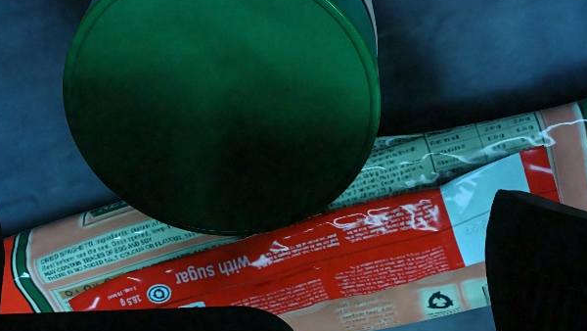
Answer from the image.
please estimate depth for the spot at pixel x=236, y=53 That's 14.9 cm.
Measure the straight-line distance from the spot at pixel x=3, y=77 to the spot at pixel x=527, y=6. Just about 16.6 cm.
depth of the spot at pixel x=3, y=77 Its depth is about 24.8 cm.
